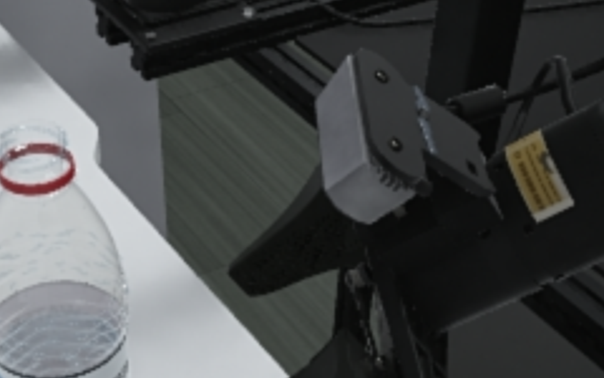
Q1. How far does the camera sit from pixel (451, 79)? No need to be exact.
A1. Approximately 72 centimetres.

Q2. Give the range difference of pixel (315, 41) relative to the clear water bottle at (36, 359). No need to be exact.
A2. Approximately 54 centimetres.

Q3. What's the range from the camera to pixel (512, 195)? No need to be exact.
A3. Approximately 42 centimetres.

Q4. Please compare pixel (592, 318) and pixel (512, 235) and say which is nearer to the camera.
A4. Pixel (512, 235).

Q5. What's the camera's distance to pixel (396, 21)? No need to be exact.
A5. Approximately 99 centimetres.

Q6. Range to pixel (595, 44)? No need to be exact.
A6. Approximately 98 centimetres.

